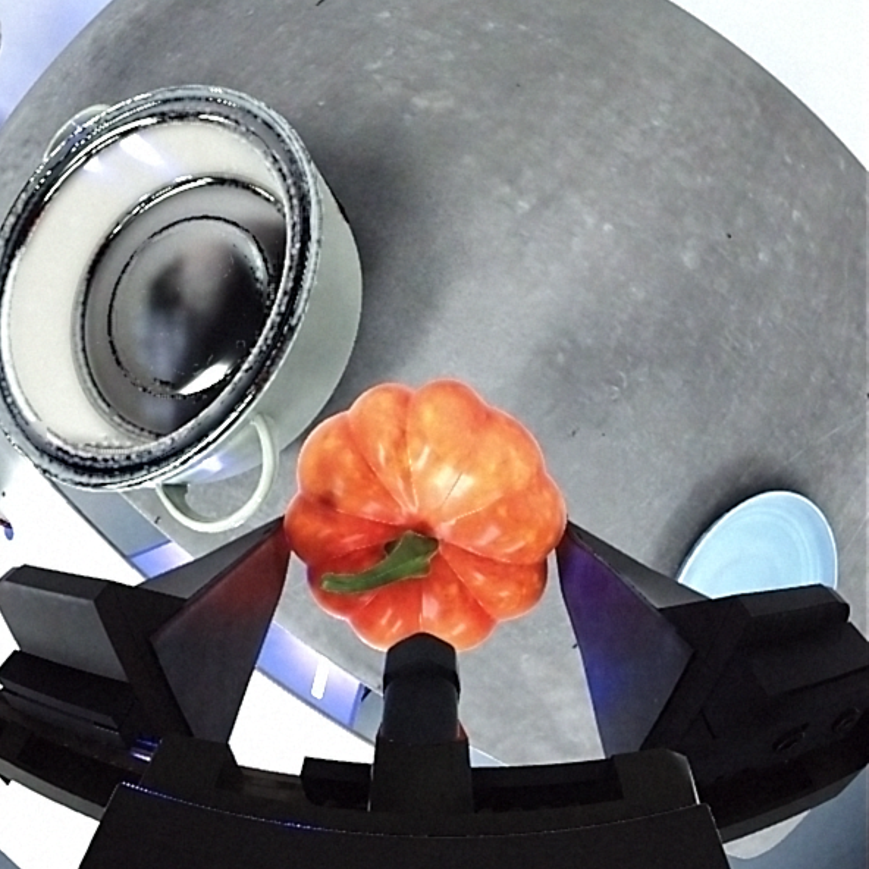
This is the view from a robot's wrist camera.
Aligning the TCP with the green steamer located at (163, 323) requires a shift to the left.
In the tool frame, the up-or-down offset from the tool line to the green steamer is 49 mm up.
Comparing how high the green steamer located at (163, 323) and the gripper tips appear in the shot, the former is higher.
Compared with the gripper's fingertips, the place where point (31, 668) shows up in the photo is lower.
